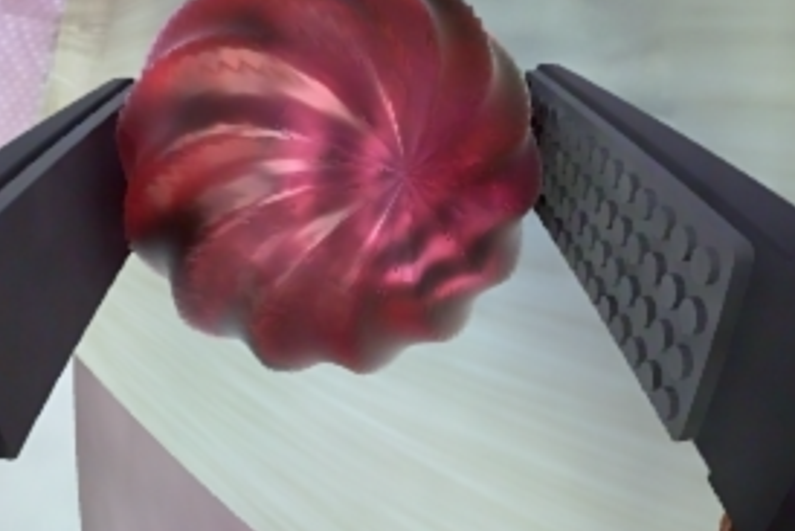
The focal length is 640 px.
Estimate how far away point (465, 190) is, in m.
0.069
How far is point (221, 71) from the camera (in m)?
0.067
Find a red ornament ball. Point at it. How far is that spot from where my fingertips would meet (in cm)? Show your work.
Where the fingertips would meet: pixel (336, 121), depth ~ 10.8 cm
Red ornament ball: pixel (332, 213), depth ~ 6.5 cm
Ahead = object depth - fingertip depth = 6.5 - 10.8 = -4.3 cm
Right of the fingertips ~ 0.2 cm
Down from the fingertips ~ 1.6 cm
Straight-line distance = sqrt(ahead**2 + right**2 + down**2) = sqrt((-4.3)**2 + 0.2**2 + 1.6**2) = 4.6 cm
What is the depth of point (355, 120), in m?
0.064
